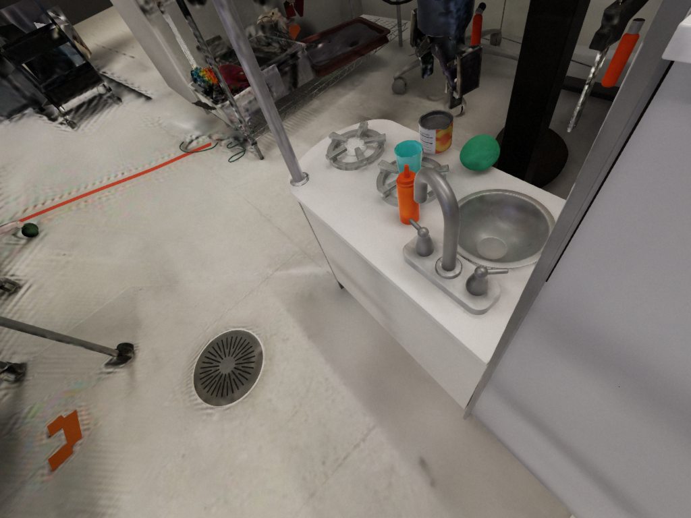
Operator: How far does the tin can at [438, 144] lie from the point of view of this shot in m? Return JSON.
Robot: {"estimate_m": 0.616}
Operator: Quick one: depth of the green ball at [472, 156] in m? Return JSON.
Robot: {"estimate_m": 0.547}
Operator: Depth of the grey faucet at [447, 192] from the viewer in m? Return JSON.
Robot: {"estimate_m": 0.362}
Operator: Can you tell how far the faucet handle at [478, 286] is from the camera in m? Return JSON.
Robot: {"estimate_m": 0.415}
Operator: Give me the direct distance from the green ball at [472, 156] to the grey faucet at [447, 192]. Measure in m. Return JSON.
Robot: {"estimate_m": 0.237}
